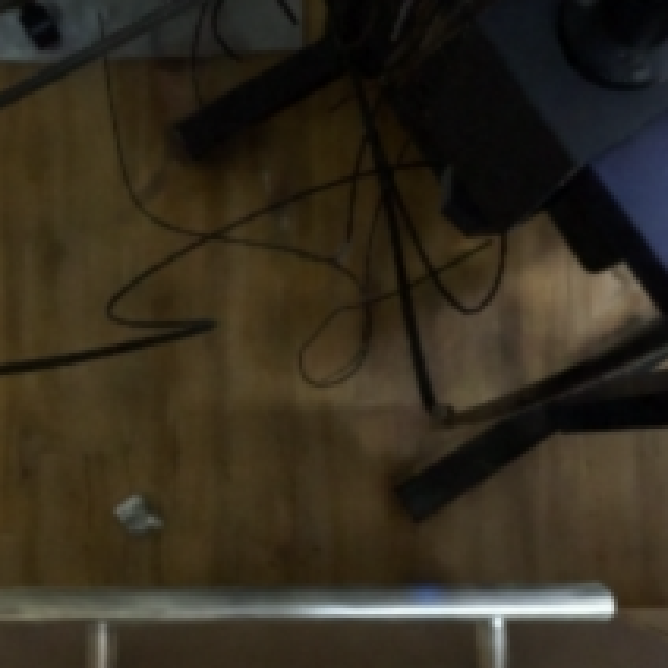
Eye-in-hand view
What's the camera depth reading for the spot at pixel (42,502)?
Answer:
76.3 cm
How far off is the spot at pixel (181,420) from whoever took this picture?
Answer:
84.7 cm
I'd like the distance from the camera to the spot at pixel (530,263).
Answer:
104.0 cm
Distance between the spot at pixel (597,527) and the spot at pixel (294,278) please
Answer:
74.1 cm
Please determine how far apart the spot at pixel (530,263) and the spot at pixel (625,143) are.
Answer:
83.8 cm
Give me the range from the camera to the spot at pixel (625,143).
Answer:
23.8 cm
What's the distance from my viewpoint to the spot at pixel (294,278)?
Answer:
95.8 cm
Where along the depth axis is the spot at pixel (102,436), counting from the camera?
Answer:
81.5 cm
